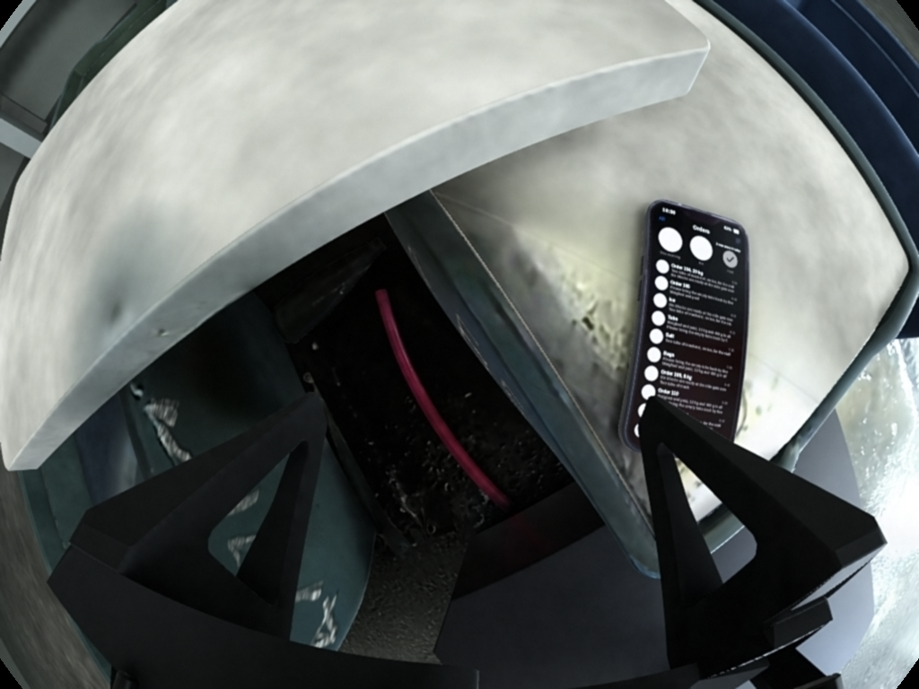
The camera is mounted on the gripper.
Operator: If we only count the gripper's forward direction, how far is point (512, 257) from the fingertips? Report lengths in inches.
Robot: 5.0 inches
Operator: Relative to my fingertips, how far to the side is the teal plastic crate at pixel (535, 387)? Report lengths in inches.
Robot: right by 1.2 inches
Operator: how far sideways is point (339, 117) from the tool tip
Report lengths in inches.
Robot: left by 2.2 inches
Operator: my fingertips and point (698, 413), less than 3 inches apart?
Robot: no
